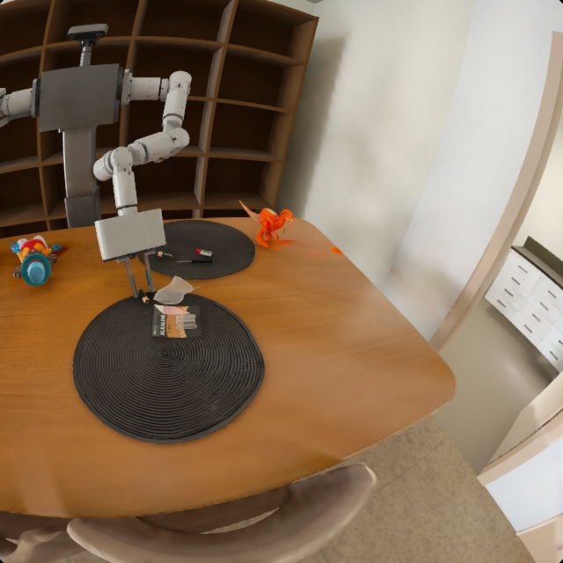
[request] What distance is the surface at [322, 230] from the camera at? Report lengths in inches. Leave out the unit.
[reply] 89.3
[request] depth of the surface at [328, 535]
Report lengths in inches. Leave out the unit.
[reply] 10.0
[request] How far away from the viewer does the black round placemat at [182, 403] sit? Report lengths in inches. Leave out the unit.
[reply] 16.5
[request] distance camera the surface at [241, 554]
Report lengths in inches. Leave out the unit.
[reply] 9.7
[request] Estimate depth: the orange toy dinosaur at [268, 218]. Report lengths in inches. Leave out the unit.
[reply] 34.9
